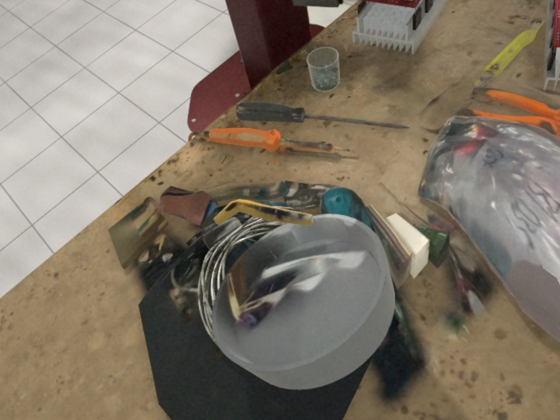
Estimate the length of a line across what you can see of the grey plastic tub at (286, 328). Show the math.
Physical span ≈ 17.6 cm
Edge pixels: (302, 389), (305, 213)
Span in the image = √((305 − 302)² + (389 − 213)²) = 176 px
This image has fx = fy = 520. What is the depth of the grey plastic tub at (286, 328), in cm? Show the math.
Distance from the camera = focal length × physical span ÷ span in the image = 520 × 17.6 ÷ 176 = 52.0 cm
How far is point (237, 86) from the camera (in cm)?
148.4
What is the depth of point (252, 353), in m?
0.496
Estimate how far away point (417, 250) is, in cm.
55.0
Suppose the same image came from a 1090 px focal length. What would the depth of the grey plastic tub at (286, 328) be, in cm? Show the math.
Distance from the camera = focal length × physical span ÷ span in the image = 1090 × 17.6 ÷ 176 = 109.0 cm
